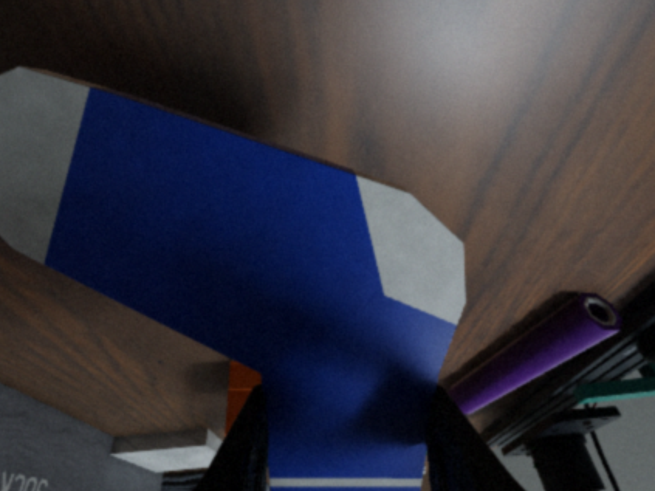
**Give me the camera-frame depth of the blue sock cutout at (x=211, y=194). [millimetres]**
83 mm

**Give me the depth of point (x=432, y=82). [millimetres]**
133 mm

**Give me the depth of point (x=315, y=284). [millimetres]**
90 mm

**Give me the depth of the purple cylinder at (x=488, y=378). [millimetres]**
328 mm

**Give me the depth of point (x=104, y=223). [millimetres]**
85 mm

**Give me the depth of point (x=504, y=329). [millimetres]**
296 mm

